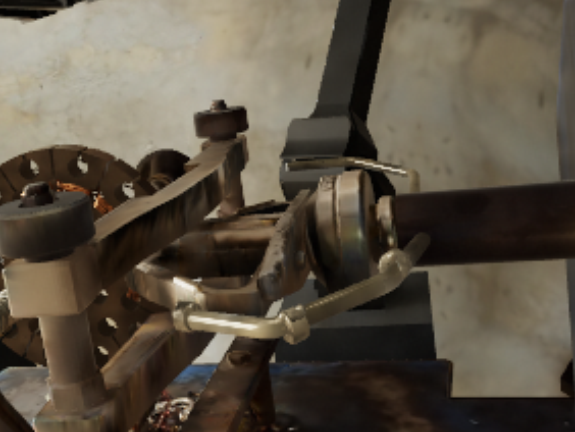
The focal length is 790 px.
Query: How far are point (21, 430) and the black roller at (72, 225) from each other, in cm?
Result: 11.4 centimetres
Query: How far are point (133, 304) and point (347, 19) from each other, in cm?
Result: 44.9 centimetres
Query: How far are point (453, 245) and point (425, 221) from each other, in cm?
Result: 1.6 centimetres
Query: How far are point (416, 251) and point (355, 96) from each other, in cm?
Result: 42.7 centimetres
